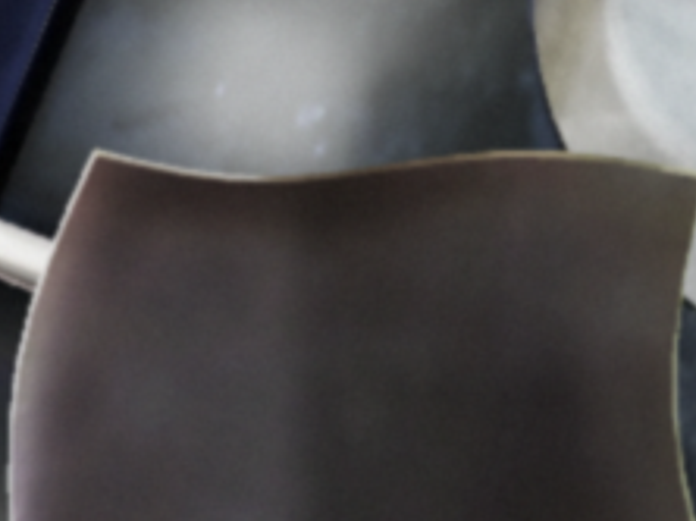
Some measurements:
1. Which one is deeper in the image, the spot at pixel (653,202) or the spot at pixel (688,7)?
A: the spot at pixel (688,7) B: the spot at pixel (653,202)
A
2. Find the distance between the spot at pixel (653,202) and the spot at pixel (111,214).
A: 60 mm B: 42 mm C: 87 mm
A
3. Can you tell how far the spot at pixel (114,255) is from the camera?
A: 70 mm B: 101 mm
B
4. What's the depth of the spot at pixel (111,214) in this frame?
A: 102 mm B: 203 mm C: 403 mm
A
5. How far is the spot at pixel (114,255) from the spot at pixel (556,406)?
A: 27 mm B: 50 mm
B
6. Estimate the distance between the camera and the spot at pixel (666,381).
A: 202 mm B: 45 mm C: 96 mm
C
